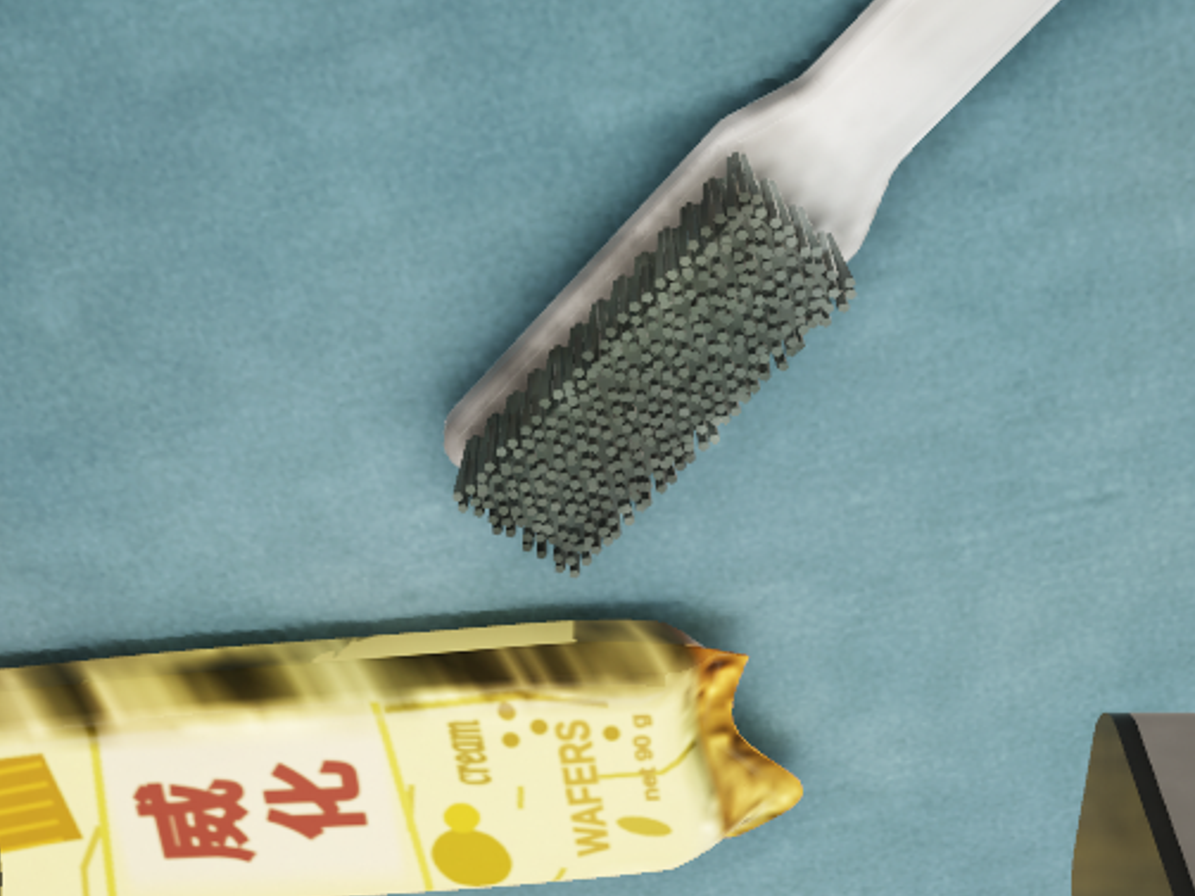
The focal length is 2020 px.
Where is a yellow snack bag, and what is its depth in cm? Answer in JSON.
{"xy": [576, 709], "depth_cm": 42.8}
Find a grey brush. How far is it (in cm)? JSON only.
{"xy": [609, 398], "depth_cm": 38.2}
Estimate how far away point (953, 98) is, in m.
0.377
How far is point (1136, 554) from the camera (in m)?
0.440
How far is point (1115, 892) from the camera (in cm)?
14.8
